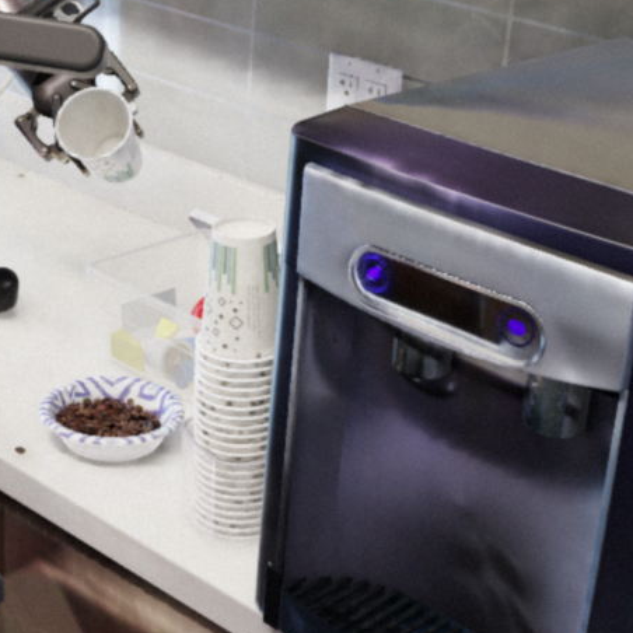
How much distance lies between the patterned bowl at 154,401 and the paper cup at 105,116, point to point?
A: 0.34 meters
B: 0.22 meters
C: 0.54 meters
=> A: 0.34 meters
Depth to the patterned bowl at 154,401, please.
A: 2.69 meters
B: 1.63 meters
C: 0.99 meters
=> B: 1.63 meters
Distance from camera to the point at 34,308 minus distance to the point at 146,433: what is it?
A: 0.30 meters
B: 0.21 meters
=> A: 0.30 meters
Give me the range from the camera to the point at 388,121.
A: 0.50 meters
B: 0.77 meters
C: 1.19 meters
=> C: 1.19 meters
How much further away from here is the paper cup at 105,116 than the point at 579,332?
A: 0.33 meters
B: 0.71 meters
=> B: 0.71 meters
